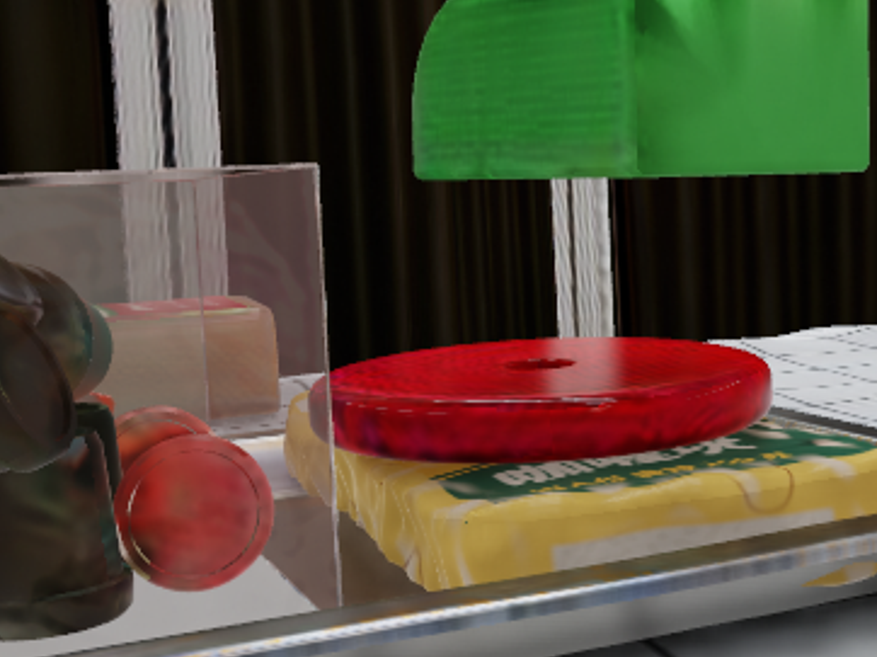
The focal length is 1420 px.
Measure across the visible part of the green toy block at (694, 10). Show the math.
Real span ~ 8.0 cm
Edges: (438, 10), (867, 10)
Span in the image = 867 - 438 = 429 px
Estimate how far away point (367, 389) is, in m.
0.280
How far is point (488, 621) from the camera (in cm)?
20.1
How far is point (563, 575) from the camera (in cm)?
21.4
